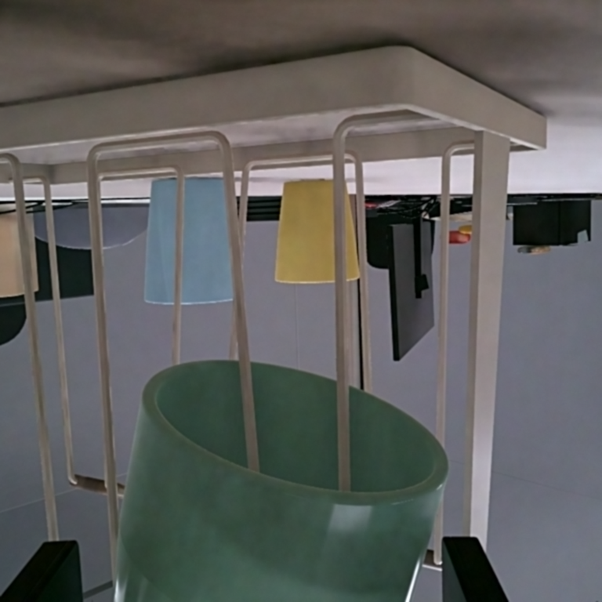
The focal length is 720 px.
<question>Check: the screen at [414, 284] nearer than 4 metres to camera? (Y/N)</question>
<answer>Y.</answer>
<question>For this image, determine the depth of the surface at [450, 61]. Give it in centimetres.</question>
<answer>About 13.5 centimetres.</answer>
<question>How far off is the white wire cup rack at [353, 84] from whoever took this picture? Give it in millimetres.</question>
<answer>About 121 millimetres.</answer>
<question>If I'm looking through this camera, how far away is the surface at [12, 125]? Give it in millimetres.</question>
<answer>About 164 millimetres.</answer>
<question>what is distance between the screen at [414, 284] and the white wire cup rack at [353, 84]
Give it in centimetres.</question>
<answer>About 178.4 centimetres.</answer>
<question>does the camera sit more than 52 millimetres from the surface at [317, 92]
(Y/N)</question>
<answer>Y.</answer>
